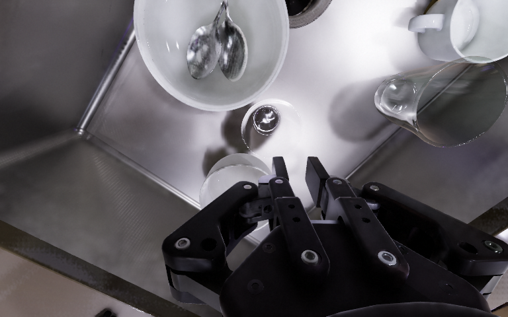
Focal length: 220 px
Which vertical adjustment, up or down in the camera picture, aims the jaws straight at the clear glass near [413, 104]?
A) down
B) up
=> B) up
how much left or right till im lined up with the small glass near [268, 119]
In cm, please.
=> 1.0 cm left.
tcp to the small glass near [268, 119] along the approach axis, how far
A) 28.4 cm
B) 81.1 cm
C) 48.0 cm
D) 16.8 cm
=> D) 16.8 cm
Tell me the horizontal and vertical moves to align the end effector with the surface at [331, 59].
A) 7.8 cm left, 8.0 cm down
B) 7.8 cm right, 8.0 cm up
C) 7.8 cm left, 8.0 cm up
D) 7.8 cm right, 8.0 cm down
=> B) 7.8 cm right, 8.0 cm up
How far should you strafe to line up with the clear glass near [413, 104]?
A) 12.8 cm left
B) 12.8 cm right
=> B) 12.8 cm right
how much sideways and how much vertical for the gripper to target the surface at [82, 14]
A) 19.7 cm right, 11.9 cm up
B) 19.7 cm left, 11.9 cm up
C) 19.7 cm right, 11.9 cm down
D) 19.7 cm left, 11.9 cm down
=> B) 19.7 cm left, 11.9 cm up
